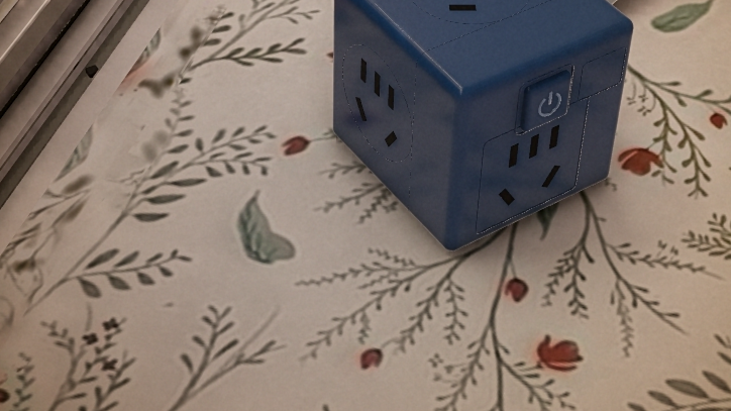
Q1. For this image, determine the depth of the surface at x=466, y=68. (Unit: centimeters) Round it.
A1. 43 cm

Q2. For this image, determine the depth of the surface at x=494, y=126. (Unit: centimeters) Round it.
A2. 43 cm

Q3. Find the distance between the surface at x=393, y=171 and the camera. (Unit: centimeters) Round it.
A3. 47 cm

